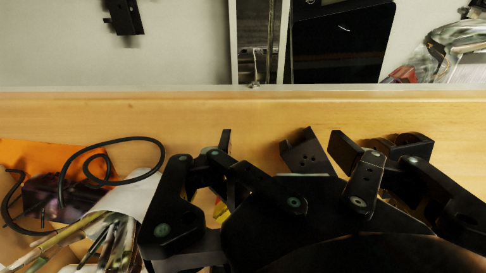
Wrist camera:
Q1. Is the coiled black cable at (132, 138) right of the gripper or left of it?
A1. left

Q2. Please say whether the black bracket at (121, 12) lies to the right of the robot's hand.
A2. nope

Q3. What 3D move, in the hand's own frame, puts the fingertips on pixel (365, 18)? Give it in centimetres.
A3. 14.5 cm right, 10.7 cm up, 15.9 cm forward

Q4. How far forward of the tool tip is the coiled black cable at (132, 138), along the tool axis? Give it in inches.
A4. 2.6 in

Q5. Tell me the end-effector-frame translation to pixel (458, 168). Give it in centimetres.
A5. 27.8 cm right, 8.6 cm down, 6.0 cm forward

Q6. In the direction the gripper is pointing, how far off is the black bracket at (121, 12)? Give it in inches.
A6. 7.3 in

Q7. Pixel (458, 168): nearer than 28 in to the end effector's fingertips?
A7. yep

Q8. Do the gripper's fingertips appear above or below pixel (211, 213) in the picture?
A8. above

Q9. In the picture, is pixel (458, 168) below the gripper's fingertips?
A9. yep

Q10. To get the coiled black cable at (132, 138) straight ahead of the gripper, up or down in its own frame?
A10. down

